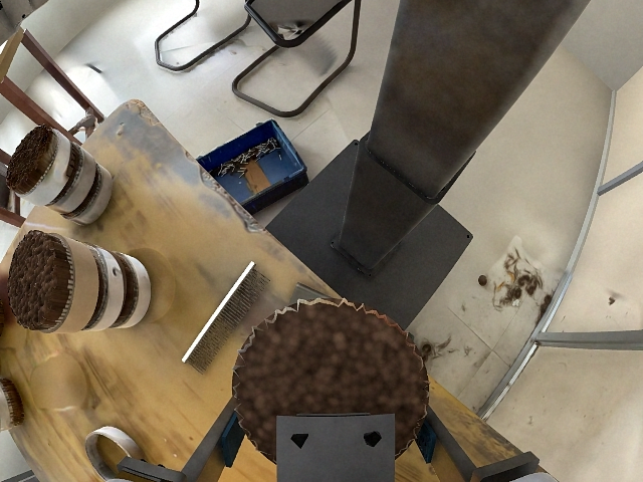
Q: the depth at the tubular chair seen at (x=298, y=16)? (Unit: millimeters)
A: 963 millimeters from the camera.
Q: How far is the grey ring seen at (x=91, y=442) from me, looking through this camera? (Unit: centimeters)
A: 26.1 centimeters.
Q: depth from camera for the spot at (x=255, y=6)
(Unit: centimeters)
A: About 99.3 centimeters.
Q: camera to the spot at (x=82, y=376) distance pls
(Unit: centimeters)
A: That's 29.8 centimeters.
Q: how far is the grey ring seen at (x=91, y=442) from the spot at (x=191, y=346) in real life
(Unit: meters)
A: Looks like 0.247 meters.
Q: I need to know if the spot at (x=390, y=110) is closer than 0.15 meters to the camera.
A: no
